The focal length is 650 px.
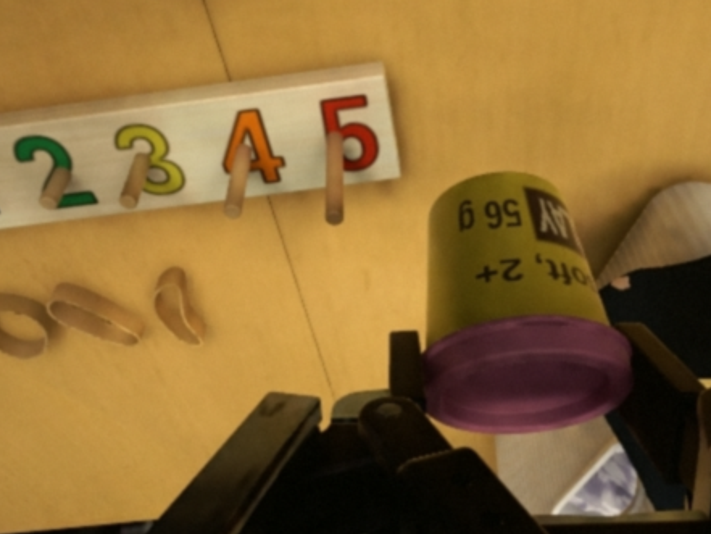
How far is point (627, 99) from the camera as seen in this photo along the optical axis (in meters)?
0.285

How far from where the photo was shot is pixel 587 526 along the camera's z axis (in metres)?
0.091

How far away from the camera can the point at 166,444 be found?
0.501 meters

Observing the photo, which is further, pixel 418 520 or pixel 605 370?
pixel 605 370

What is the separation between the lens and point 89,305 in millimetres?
371

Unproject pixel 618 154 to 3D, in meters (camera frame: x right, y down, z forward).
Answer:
(0.127, -0.055, 0.307)

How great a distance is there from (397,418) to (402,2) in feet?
0.630

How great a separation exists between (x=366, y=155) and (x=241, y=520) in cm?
21.9

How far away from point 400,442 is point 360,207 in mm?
231

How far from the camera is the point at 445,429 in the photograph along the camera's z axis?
0.490 metres

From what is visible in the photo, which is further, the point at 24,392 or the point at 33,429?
the point at 33,429

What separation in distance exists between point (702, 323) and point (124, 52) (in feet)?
0.824

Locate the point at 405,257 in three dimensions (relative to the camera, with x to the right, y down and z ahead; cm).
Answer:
(2.8, -0.5, 35.8)

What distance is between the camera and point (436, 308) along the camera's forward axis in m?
0.157

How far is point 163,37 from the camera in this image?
0.269 metres

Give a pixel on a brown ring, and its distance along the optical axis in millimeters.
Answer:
(31, 308), 378 millimeters

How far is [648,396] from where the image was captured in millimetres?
139
